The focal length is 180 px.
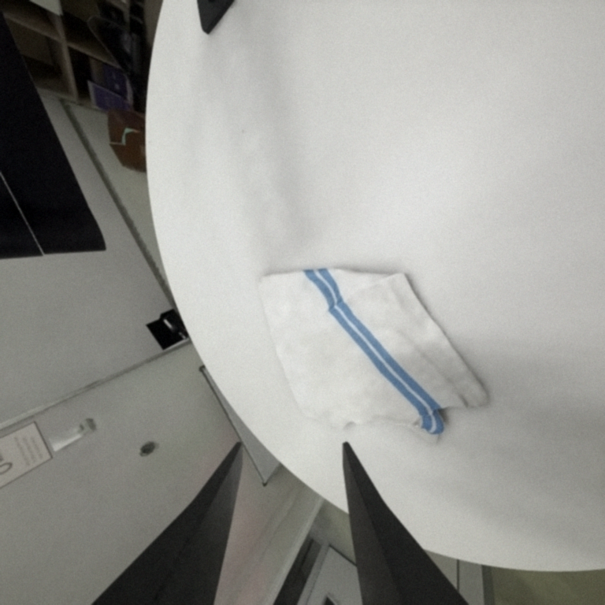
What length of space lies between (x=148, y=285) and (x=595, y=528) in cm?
173.2

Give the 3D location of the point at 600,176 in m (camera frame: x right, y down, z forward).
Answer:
(0.157, -0.066, 0.095)

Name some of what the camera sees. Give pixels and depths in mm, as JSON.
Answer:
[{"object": "white cloth", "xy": [349, 373], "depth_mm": 221}]

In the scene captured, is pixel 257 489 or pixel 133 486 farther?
pixel 257 489

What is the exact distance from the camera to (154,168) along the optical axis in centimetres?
41.3

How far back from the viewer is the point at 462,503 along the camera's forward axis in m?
0.203

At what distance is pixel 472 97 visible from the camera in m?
0.112

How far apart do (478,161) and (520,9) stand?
6.5 cm

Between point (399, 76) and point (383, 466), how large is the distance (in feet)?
1.390

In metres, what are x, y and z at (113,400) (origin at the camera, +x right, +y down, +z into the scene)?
(-1.008, 0.522, 0.960)

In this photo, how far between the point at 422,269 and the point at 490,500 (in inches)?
9.70

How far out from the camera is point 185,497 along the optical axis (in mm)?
982

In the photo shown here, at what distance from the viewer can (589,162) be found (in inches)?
3.76

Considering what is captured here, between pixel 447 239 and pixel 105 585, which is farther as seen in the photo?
pixel 105 585

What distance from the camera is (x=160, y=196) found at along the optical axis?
0.439 metres

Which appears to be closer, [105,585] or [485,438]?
[485,438]

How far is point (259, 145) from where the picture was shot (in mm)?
218

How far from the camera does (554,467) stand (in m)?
0.144
